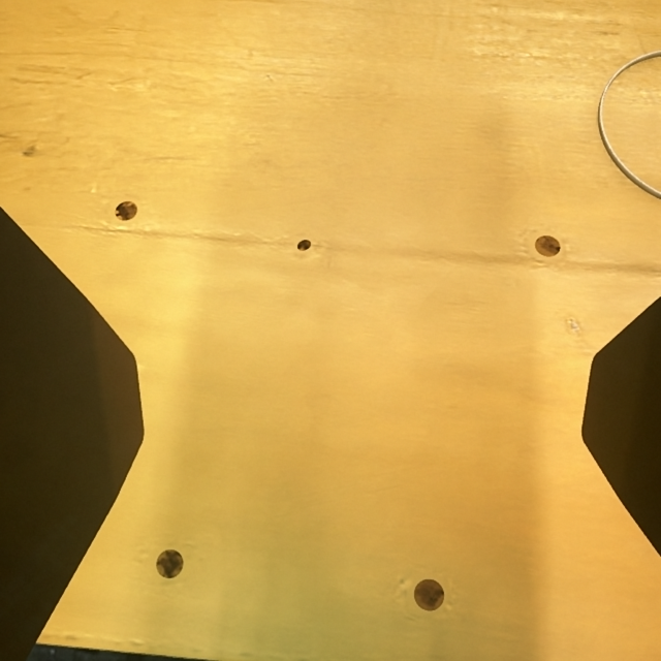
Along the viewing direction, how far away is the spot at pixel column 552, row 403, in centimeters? 24.5 centimeters or so.
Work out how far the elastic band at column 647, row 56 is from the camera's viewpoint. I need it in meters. Approximately 0.302 meters.
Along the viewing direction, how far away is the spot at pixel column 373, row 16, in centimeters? Around 31.5 centimeters.
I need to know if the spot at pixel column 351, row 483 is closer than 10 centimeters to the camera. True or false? False
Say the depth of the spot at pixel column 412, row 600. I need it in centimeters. It's about 22.0 centimeters away.
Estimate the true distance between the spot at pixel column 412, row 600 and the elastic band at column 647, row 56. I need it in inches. That's roughly 9.4 inches.
